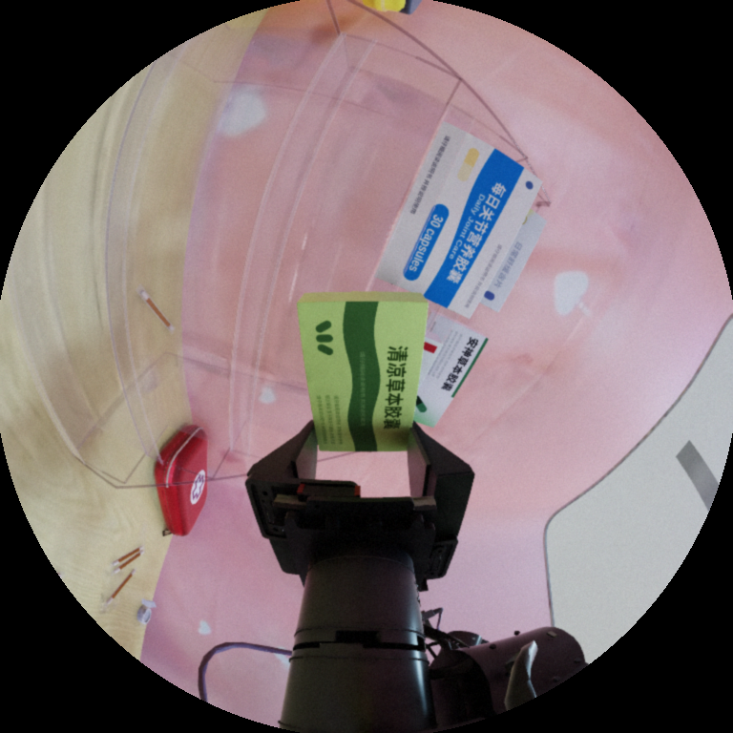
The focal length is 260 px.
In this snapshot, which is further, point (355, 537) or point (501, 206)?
point (501, 206)

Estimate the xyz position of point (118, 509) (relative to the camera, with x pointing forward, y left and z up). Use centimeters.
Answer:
(16.4, 29.0, -16.7)

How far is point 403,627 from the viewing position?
6.1 cm

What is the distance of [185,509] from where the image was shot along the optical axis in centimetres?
29.0

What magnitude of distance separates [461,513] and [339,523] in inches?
2.90

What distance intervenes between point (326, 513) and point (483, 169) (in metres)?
0.214

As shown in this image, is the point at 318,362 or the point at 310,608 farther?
the point at 318,362

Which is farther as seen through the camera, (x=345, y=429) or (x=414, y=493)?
(x=345, y=429)

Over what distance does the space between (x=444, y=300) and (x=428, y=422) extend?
158 mm

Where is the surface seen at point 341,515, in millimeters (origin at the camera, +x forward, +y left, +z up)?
(107, 12, -71)

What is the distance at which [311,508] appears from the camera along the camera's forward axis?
0.106 metres

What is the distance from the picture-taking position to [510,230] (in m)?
0.136

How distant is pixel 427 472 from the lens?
13.5 cm

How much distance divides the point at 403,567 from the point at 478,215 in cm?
20.4

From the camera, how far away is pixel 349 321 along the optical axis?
138 millimetres

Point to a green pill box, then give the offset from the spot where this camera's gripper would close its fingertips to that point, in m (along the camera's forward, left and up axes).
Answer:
(366, 408), offset (-0.030, -0.003, 0.026)

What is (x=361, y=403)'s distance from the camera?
0.554 ft

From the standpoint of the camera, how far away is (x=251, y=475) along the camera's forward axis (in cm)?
11.9
